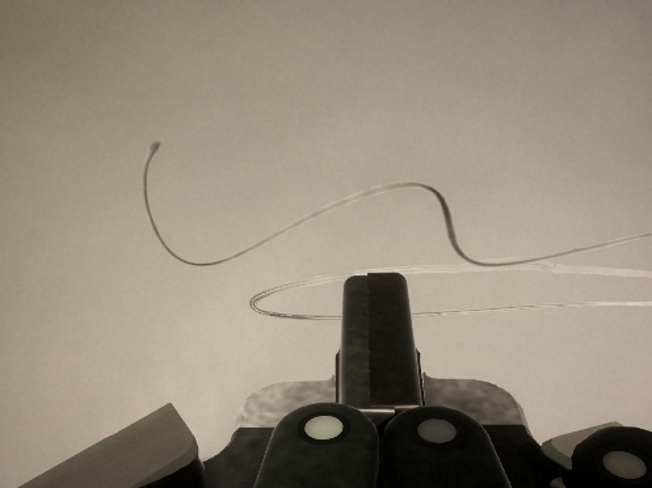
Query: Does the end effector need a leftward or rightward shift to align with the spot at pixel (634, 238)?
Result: right
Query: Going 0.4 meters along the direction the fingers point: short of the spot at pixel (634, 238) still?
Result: no
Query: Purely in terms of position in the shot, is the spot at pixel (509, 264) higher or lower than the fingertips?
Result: higher
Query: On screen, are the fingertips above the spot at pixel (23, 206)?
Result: no
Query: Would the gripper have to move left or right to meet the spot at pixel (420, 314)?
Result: right
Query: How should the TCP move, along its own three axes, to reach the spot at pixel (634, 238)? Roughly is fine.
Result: 0.13 meters right / 0.07 meters down / 0.21 meters forward
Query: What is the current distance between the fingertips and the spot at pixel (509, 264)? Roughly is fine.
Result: approx. 0.24 meters
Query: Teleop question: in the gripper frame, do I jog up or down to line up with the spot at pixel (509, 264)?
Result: down
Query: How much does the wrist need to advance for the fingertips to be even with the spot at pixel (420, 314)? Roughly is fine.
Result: approx. 0.22 meters
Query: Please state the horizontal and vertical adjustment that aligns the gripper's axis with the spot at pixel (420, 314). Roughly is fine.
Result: 0.03 meters right / 0.12 meters down
